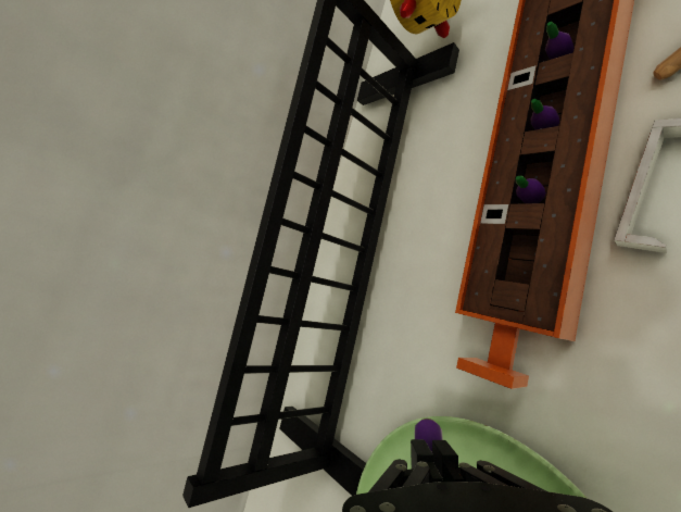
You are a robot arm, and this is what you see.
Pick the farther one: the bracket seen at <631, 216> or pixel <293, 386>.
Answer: Looks like pixel <293, 386>.
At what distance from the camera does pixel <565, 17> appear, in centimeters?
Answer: I'd say 23.3 cm.
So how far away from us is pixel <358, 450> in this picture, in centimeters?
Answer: 31.0 cm or so.
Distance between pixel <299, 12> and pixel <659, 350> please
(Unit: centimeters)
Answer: Roughly 44.1 cm.
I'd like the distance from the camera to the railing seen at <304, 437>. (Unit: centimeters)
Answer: Looks like 34.8 cm.
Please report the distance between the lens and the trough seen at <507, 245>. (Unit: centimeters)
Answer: The camera is 22.8 cm from the trough seen at <507, 245>.
